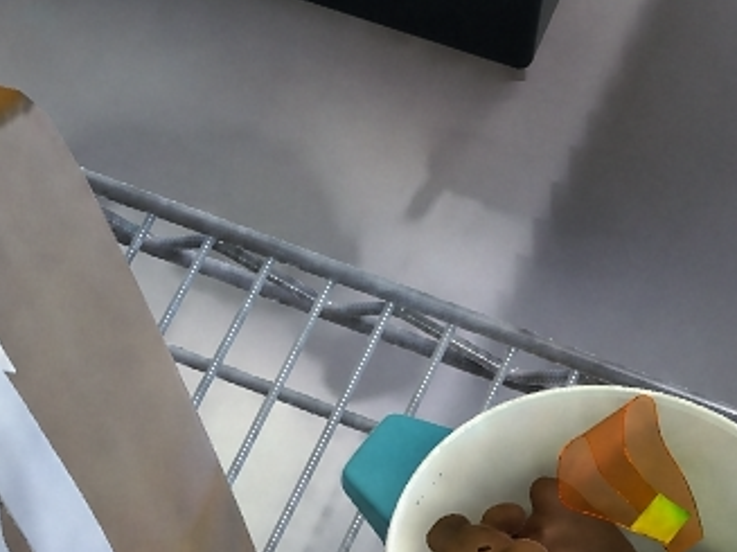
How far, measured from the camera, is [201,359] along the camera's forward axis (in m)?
1.06

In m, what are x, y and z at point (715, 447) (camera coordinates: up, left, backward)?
(-0.048, -0.097, -0.986)

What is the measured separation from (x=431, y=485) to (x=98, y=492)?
0.12 m

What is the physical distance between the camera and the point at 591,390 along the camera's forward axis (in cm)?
98.0

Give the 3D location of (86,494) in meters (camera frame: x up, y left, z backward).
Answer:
(-0.055, 0.071, -0.888)

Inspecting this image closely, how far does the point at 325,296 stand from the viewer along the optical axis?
1.07 m

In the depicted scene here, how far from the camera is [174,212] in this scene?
42.47 inches

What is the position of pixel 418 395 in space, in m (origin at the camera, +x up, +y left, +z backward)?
(-0.036, -0.015, -1.049)

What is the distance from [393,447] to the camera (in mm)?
971

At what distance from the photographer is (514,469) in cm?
100.1

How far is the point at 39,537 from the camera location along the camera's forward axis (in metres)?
0.79

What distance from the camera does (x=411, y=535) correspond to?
97.5cm

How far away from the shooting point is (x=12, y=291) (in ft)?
2.79
